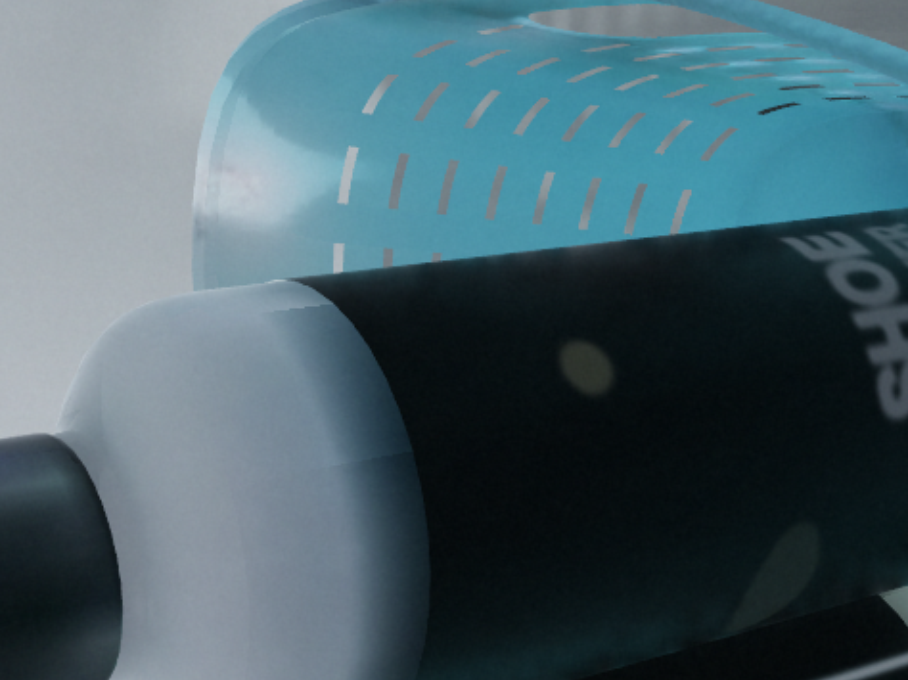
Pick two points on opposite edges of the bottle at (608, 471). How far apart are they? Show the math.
Actual size ≈ 4.9 cm
Opposite edges: (562, 247), (647, 658)
Size in pixels = √((647 - 562)² + (658 - 247)²) = 420 px
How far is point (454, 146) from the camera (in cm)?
28.2
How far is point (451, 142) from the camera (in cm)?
28.1
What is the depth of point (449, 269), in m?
0.200
